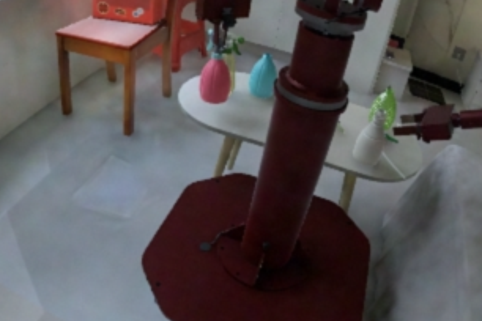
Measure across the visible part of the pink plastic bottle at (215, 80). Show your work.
True span ≈ 12.4 cm
Endpoints: (215, 60), (215, 103)
Span in the image = 103 - 60 = 43 px
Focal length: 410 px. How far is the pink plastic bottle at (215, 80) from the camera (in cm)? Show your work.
Depth = focal length × true span / span in the image = 410 × 12.4 / 43 = 118.2 cm
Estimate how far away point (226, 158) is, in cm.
130.0
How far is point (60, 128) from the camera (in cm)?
178.0
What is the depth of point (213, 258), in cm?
101.8
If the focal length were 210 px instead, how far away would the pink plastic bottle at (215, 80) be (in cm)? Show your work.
Depth = focal length × true span / span in the image = 210 × 12.4 / 43 = 60.6 cm
